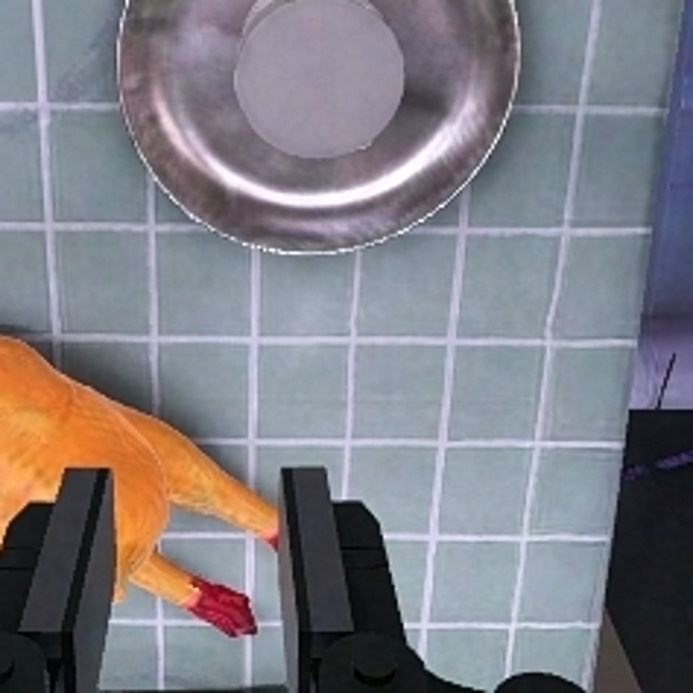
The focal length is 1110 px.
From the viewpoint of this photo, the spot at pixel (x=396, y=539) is 491 millimetres away.
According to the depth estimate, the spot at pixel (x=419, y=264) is 427 millimetres from the camera.
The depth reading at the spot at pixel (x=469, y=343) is 445 millimetres.
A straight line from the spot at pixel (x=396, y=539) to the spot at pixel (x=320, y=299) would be 120 millimetres long.
